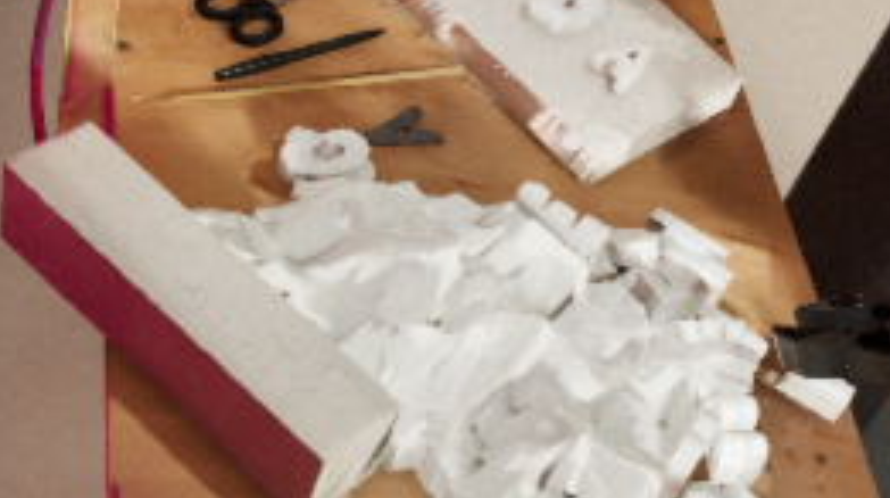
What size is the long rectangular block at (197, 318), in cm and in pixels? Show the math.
True span ≈ 27.5 cm
Edge pixels: (23, 153), (365, 477)
Span in pixels = √((365 - 23)² + (477 - 153)²) = 471 px
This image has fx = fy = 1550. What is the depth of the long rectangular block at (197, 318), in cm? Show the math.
Distance from the camera = focal length · true span / span in pixels = 1550 · 27.5 / 471 = 90.5 cm
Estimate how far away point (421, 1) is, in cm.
118.9
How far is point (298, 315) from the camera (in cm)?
90.6
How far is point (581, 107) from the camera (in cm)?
116.1
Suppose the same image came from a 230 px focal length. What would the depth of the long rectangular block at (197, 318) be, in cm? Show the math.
Distance from the camera = focal length · true span / span in pixels = 230 · 27.5 / 471 = 13.4 cm
